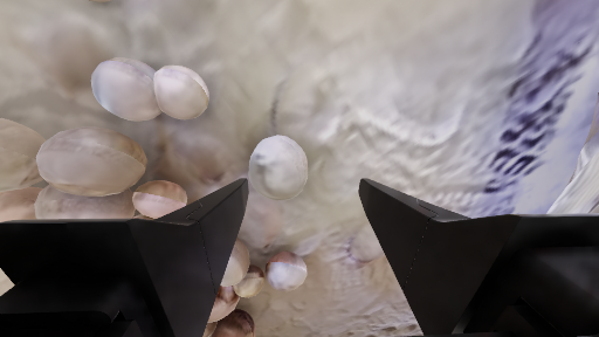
**Question:** Which is at a greater distance from the camera, the smooth elongated ellipsoid at pixel (85, 149) or the spot at pixel (221, 288)?
[A] the spot at pixel (221, 288) [B] the smooth elongated ellipsoid at pixel (85, 149)
**Answer:** [A] the spot at pixel (221, 288)

**Question:** Tell me how far it is between the spot at pixel (455, 236) and the spot at pixel (25, 217).
[A] 0.471 m [B] 1.591 m [C] 0.866 m [D] 0.257 m
**Answer:** [D] 0.257 m

**Question:** Need the farther of the spot at pixel (232, 232) and the spot at pixel (455, 236) from the camera.
[A] the spot at pixel (455, 236) [B] the spot at pixel (232, 232)
**Answer:** [B] the spot at pixel (232, 232)

**Question:** Tell me how far it is between the smooth elongated ellipsoid at pixel (85, 149) and the spot at pixel (73, 270).
[A] 0.059 m [B] 0.017 m [C] 0.110 m [D] 0.031 m
**Answer:** [C] 0.110 m

**Question:** Camera-to-spot at pixel (259, 190) range?
[A] 0.312 m [B] 0.147 m [C] 0.069 m [D] 0.032 m
**Answer:** [B] 0.147 m

**Question:** depth check: the spot at pixel (33, 142) vs the spot at pixel (73, 270), which is farther
[A] the spot at pixel (73, 270) [B] the spot at pixel (33, 142)
**Answer:** [B] the spot at pixel (33, 142)

**Question:** Find the depth of the spot at pixel (25, 217).
[A] 0.236 m [B] 0.137 m [C] 0.407 m [D] 0.701 m
**Answer:** [B] 0.137 m

